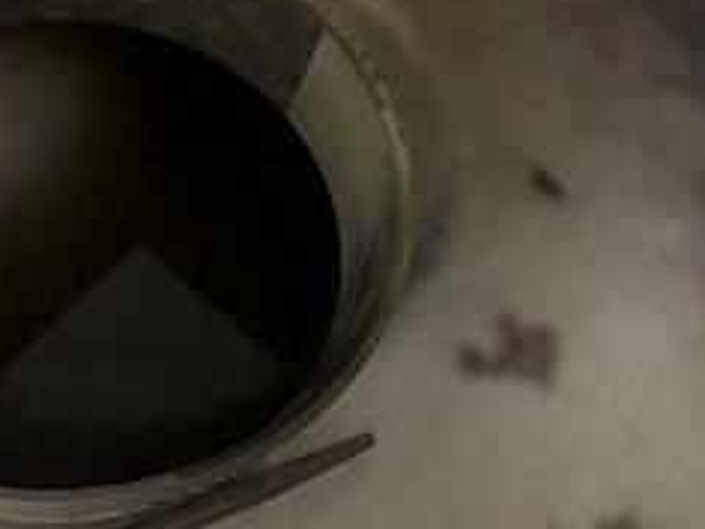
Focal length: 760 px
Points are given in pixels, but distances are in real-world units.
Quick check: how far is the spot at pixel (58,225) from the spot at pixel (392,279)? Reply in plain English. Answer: Between the spot at pixel (58,225) and the spot at pixel (392,279), the distance is 5.1 cm.
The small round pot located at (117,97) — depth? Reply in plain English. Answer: Along the camera's viewing axis, the small round pot located at (117,97) is 12.3 cm out.
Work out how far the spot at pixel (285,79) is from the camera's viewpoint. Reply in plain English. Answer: From where the picture was taken, the spot at pixel (285,79) is about 12.6 cm away.
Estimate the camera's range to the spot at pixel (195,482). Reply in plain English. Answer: The distance between the lens and the spot at pixel (195,482) is 8.1 cm.
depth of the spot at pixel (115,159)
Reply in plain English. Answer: The image puts the spot at pixel (115,159) at a depth of 11.9 cm.
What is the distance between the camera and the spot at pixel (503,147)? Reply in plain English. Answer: Relative to the camera, the spot at pixel (503,147) sits at a depth of 16.5 cm.
